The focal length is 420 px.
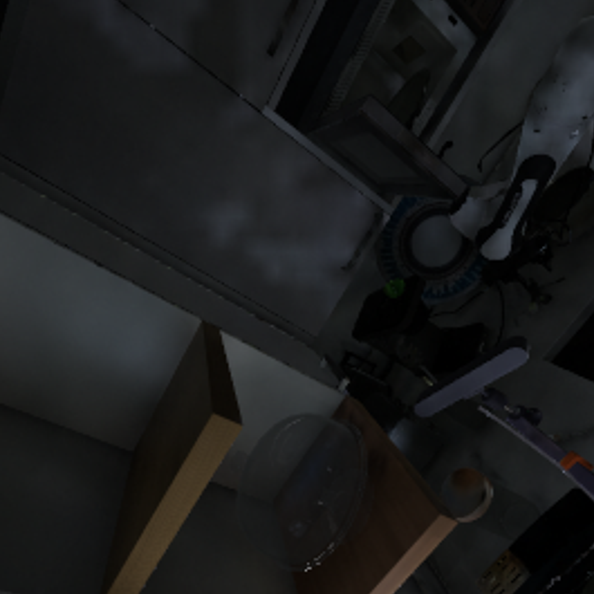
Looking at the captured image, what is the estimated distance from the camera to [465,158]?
1.77 m

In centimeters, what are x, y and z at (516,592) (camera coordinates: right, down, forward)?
(41.7, 56.3, 65.8)

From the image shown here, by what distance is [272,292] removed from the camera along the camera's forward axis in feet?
4.22

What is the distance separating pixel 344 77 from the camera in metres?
1.30

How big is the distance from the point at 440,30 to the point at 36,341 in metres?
1.21

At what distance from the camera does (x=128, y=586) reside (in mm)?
419

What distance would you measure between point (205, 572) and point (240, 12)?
3.867 ft

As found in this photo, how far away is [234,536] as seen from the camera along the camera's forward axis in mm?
717

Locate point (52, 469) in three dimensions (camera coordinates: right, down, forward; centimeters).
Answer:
(-42.7, 31.0, 64.5)

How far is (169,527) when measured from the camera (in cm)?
42.0

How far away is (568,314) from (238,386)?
94.1 cm

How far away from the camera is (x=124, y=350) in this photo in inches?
31.23

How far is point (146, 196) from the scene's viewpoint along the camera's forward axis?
118.2 cm

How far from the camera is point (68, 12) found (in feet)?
3.64

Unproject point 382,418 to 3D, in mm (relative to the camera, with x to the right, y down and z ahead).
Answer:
(271, 429, 1308)
